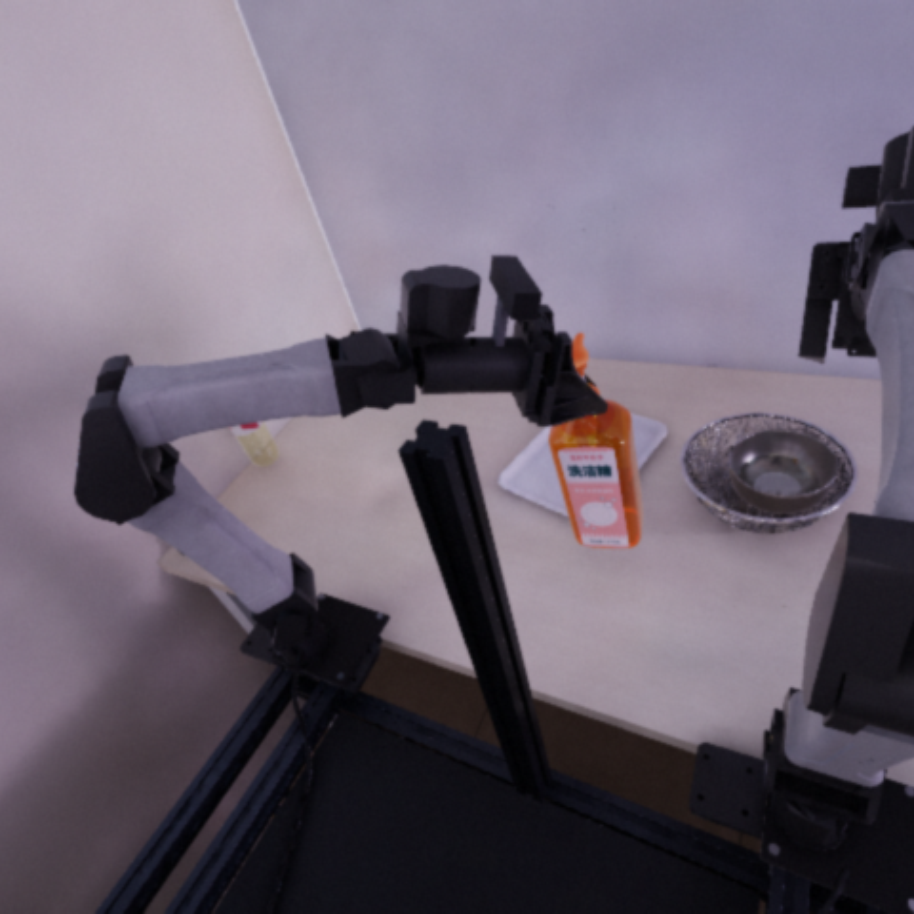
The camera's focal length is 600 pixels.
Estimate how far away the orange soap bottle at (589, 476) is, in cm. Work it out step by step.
Physical size ≈ 9.1 cm
Endpoints: (559, 480), (637, 470)
Size in the image = √((637 − 559)² + (480 − 470)²) = 79 px
Distance from the camera = focal length × physical size / size in the image = 600 × 9.1 / 79 = 69.1 cm
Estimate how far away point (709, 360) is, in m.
1.11
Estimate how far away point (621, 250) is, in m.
1.04
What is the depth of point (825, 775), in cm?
48.4
